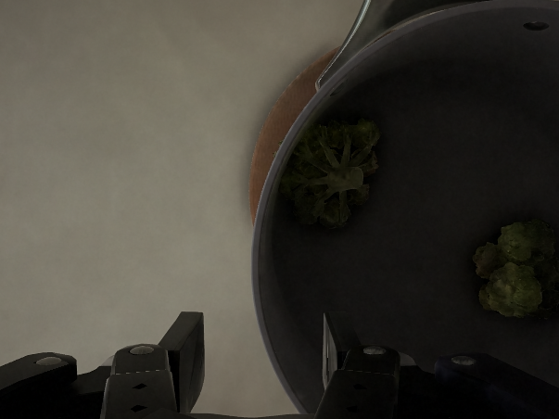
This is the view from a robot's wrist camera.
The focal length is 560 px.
Q1. Point the gripper at the broccoli near (325, 178): going by the camera picture, up or down?
A1. up

Q2. closer to the fingers: the surface at (295, 147) or the surface at (287, 47)
A2. the surface at (295, 147)

Q3. what's the side-to-side gap from the fingers to the broccoli near (325, 178)
A3. right: 1.1 inches

Q4. Is the green vegetable near (493, 261) on the gripper's right or left side?
A4. right

Q5. Tool tip moves 2 inches along its heading. Still short of the broccoli near (325, 178) afterwards?
A5. yes

Q6. With 4 inches more along my pointing direction, would I still be short of the green vegetable near (493, 261)?
A6. yes

